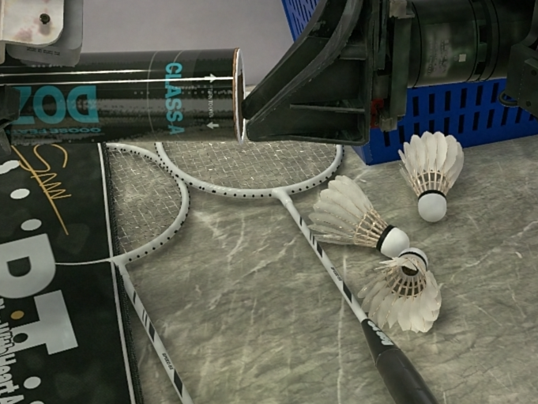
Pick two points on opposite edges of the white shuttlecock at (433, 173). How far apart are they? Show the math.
Real span ≈ 6.1 cm
Edge pixels: (408, 186), (463, 160)
Span in the image = √((463 - 408)² + (186 - 160)²) = 61 px
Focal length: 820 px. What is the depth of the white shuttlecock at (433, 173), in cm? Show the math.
Depth = focal length × real span / span in the image = 820 × 6.1 / 61 = 82.0 cm
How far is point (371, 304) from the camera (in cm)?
67.2
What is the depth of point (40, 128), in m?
0.573
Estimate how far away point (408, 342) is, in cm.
65.3
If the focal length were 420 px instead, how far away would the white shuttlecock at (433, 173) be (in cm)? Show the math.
Depth = focal length × real span / span in the image = 420 × 6.1 / 61 = 42.0 cm
